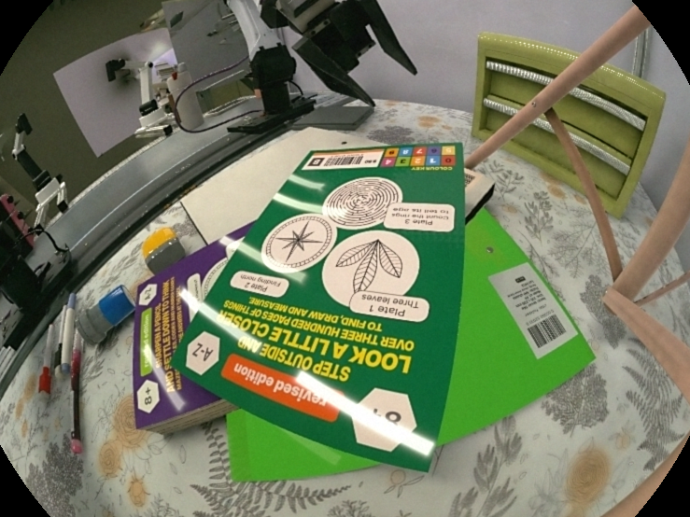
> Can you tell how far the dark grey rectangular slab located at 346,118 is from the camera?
about 451 millimeters
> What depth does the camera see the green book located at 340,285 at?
about 122 millimeters
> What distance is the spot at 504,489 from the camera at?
about 89 millimeters
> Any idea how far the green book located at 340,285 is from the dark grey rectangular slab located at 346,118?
about 427 millimeters
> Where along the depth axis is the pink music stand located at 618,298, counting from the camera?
about 94 millimeters
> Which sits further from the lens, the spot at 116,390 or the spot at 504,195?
the spot at 504,195
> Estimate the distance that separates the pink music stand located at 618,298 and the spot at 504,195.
about 199 millimeters
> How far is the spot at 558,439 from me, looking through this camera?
about 99 millimeters
